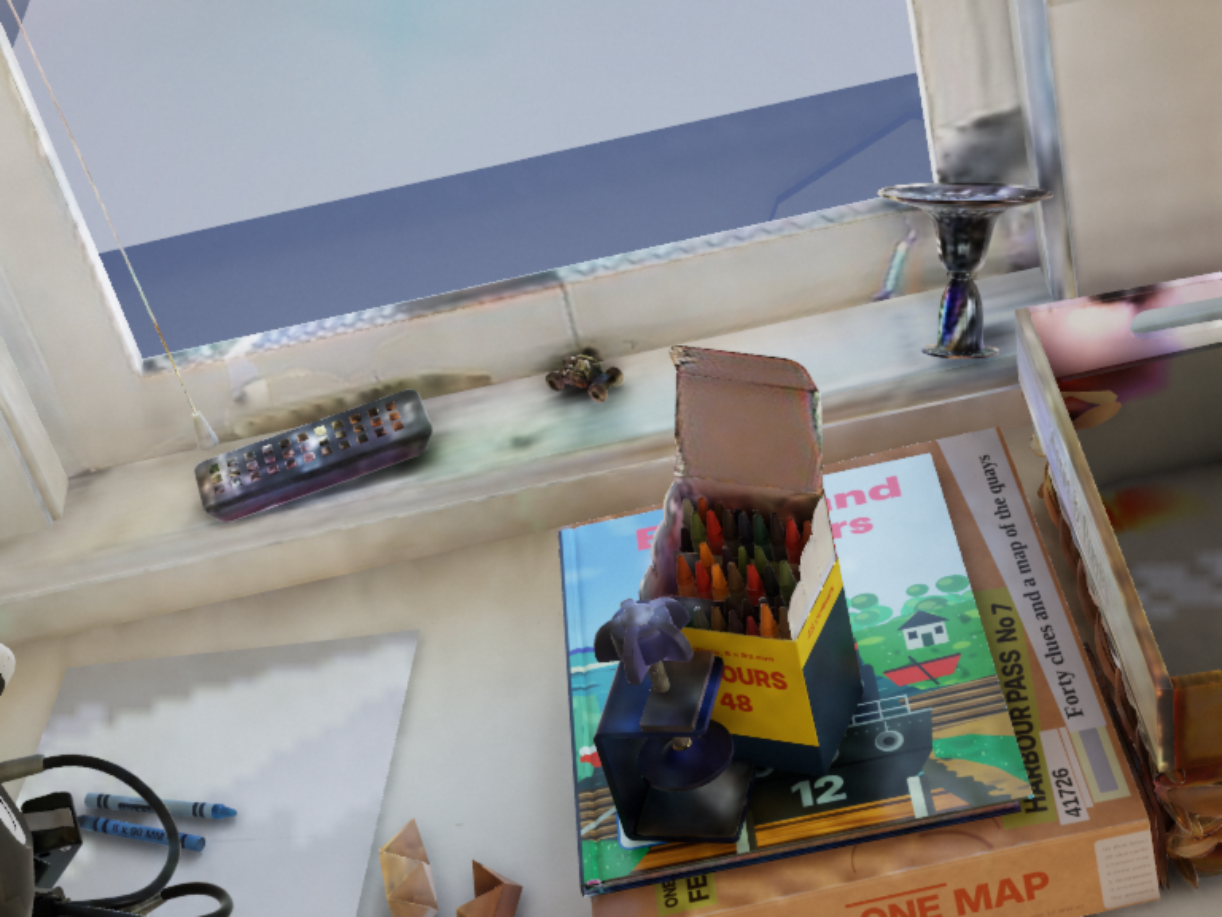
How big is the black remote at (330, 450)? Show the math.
Physical size ≈ 13.5 cm
Edge pixels: (200, 497), (427, 417)
Size in the image = √((427 - 200)² + (497 - 417)²) = 241 px
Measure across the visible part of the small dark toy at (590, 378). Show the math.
Physical size ≈ 3.6 cm
Edge pixels: (560, 370), (618, 386)
Size in the image = √((618 - 560)² + (386 - 370)²) = 60 px
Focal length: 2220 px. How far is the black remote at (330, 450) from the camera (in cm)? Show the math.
Depth = focal length × physical size / size in the image = 2220 × 13.5 / 241 = 124.4 cm
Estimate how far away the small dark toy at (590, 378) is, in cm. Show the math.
Depth = focal length × physical size / size in the image = 2220 × 3.6 / 60 = 133.2 cm
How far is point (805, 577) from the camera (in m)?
0.97
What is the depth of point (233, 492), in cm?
124.5
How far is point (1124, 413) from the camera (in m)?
1.19
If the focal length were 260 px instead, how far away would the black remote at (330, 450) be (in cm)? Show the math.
Depth = focal length × physical size / size in the image = 260 × 13.5 / 241 = 14.6 cm
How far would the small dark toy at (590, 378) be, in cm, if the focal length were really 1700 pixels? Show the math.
Depth = focal length × physical size / size in the image = 1700 × 3.6 / 60 = 102.0 cm
